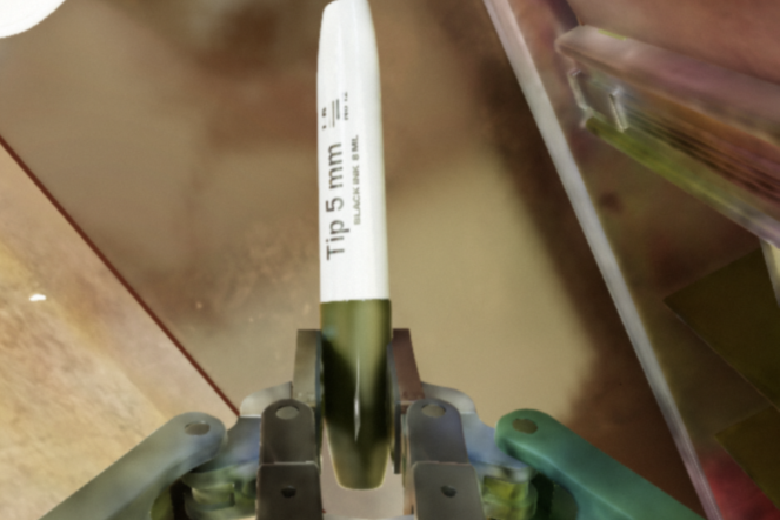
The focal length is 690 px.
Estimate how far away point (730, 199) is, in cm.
24.0
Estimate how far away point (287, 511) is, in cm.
11.9
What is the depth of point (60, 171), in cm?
32.7
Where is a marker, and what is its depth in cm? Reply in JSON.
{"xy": [342, 265], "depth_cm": 18.6}
